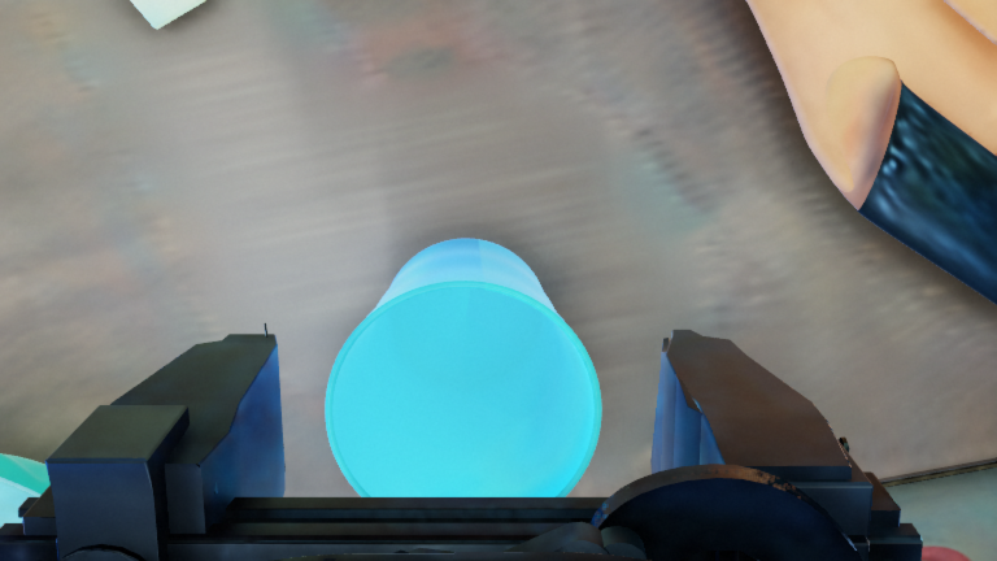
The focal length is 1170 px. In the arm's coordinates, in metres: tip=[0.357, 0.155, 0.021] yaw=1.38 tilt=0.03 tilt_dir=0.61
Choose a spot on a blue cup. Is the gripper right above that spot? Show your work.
Blue cup: pixel (400, 407)
Spot straight below the gripper: (472, 293)
Offset right in the image ≈ -0.013 m
Offset up in the image ≈ -0.016 m
Image right, in the arm's axes = (cos(yaw), sin(yaw)) = (cos(1.38), sin(1.38)) = (0.190, 0.982)
Image up, in the arm's axes = (-sin(yaw), cos(yaw)) = (-0.982, 0.190)
Move = offset right × image right + offset up × image up = -0.013 × (0.190, 0.982) + (-0.016) × (-0.982, 0.190) = (0.013, -0.016) m
New position = tip + move = (0.357, 0.155) + (0.013, -0.016) = (0.370, 0.139) m
Distance to move = √(0.013² + (-0.016)²) = 0.021 m
Lined up (within 0.02 m)? 0.021 ≥ 0.02, so no
